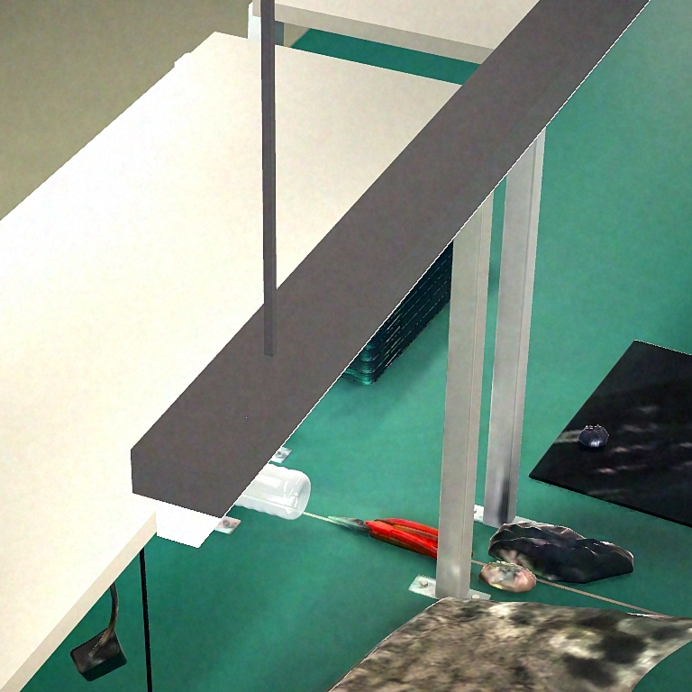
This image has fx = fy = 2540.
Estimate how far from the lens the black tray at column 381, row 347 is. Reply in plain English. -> From the viewpoint of this photo, the black tray at column 381, row 347 is 11.2 ft away.
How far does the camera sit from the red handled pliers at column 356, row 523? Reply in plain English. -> In this image, the depth of the red handled pliers at column 356, row 523 is roughly 10.3 ft.
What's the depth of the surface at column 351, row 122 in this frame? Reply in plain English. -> The scene depth at the surface at column 351, row 122 is 8.7 ft.
